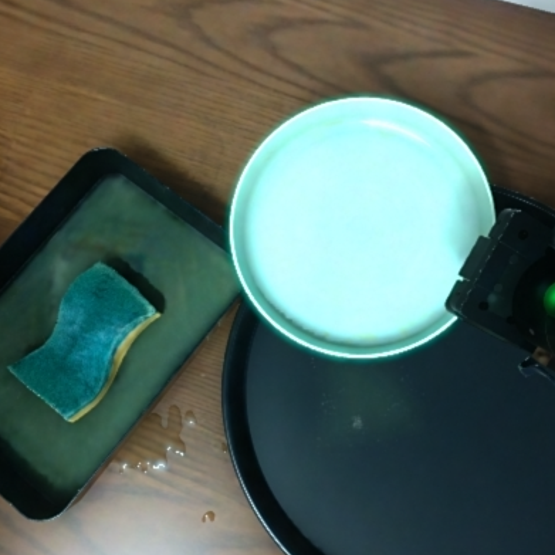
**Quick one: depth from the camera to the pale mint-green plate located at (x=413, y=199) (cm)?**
~46 centimeters

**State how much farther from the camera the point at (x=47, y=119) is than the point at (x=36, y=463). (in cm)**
~9 centimeters

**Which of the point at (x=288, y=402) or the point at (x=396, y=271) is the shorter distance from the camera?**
The point at (x=396, y=271)

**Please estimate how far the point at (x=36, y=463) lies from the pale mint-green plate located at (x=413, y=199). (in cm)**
~37 centimeters

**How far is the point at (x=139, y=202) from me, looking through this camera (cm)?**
~58 centimeters

